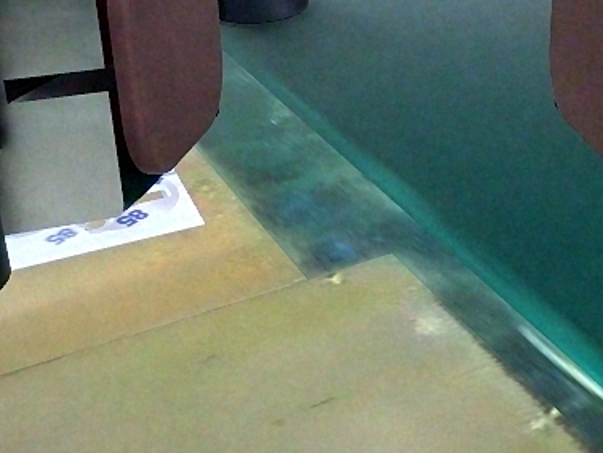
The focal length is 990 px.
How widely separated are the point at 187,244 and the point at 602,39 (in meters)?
0.239

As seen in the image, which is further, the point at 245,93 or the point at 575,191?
the point at 245,93

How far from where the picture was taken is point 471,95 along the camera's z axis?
0.463 m

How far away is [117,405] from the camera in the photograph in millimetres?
272

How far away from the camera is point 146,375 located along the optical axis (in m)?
0.283

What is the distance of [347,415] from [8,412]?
0.092 metres

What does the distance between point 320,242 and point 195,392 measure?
0.276ft

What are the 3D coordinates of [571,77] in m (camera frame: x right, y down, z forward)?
(0.036, -0.020, 0.129)

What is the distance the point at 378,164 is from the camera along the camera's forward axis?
16.12 inches

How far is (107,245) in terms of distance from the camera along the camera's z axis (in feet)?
1.114

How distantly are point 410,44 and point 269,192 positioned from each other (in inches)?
7.45

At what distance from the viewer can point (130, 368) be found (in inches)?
11.25

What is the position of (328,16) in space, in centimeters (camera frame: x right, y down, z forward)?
(1.6, -12.1, 57.1)

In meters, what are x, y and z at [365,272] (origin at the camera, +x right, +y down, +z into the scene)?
(0.021, 0.015, 0.319)

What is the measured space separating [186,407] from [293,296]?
2.22 inches

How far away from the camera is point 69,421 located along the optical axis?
0.268m

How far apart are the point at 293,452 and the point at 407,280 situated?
8.2 centimetres

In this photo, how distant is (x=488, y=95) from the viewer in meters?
0.462

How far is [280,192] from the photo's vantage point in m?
0.371
